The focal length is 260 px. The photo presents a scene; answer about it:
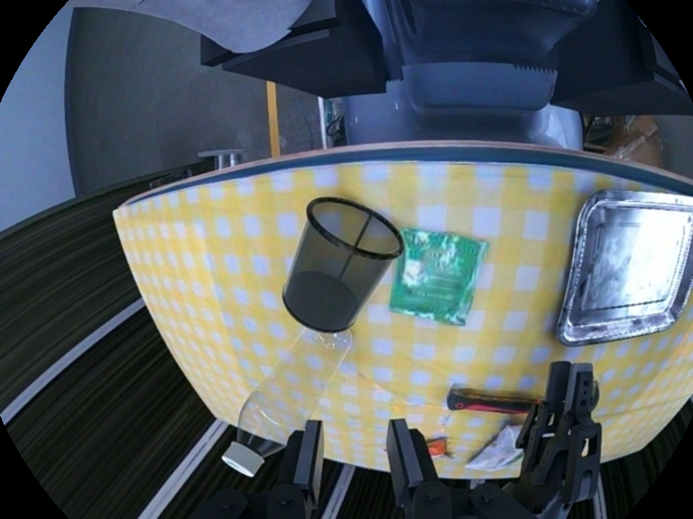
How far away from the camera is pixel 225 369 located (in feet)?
1.629

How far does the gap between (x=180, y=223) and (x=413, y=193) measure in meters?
0.345

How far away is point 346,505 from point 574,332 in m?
0.906

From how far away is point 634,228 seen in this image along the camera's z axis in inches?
6.13

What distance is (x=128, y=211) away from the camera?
0.397 m

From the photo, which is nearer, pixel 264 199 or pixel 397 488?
pixel 397 488

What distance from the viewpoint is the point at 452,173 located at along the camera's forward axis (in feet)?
0.702

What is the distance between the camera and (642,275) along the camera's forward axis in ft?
0.544

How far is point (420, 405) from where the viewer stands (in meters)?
0.352

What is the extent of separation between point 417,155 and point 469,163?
1.90 inches

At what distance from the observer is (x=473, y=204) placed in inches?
8.63

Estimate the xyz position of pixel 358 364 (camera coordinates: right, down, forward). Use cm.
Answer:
(1.7, 14.9, 35.0)

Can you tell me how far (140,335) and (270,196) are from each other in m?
1.057

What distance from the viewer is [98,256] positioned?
0.664m

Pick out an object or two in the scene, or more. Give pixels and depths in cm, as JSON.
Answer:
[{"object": "black mesh pen holder", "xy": [321, 271], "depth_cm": 19.8}, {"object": "clear bottle", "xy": [284, 405], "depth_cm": 19.3}, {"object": "green flat packet", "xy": [445, 287], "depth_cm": 25.6}, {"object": "metal tray", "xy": [632, 281], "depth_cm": 17.4}, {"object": "white printed bag", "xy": [507, 438], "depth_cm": 30.2}]

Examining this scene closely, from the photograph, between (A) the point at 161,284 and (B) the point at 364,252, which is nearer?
(B) the point at 364,252

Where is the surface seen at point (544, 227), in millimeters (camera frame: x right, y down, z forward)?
(191, -31, 202)

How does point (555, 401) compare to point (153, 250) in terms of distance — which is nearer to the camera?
point (555, 401)
